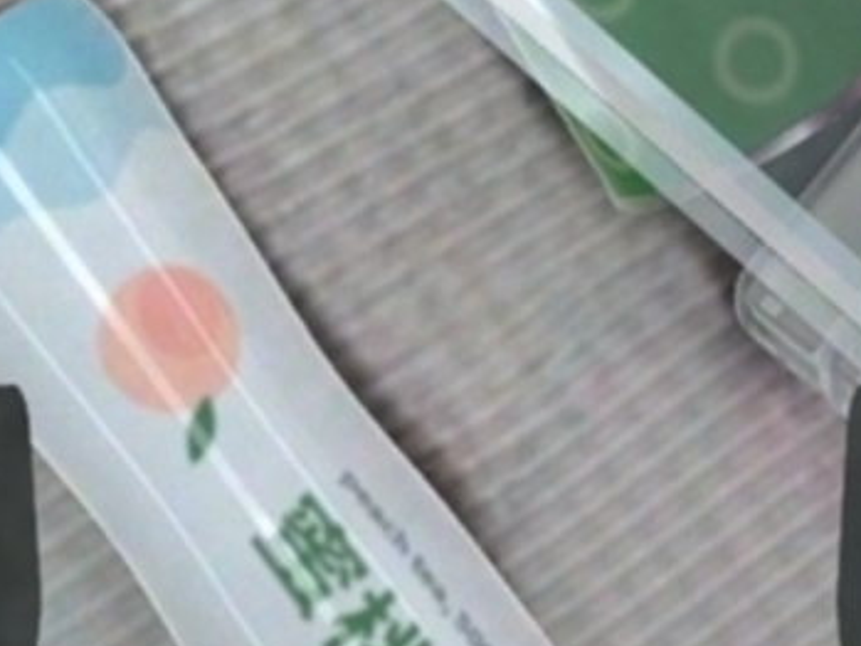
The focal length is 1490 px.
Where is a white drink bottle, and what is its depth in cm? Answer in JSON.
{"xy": [57, 274], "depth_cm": 26.5}
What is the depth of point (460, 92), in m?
0.328
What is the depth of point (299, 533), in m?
0.277
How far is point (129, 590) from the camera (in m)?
0.333
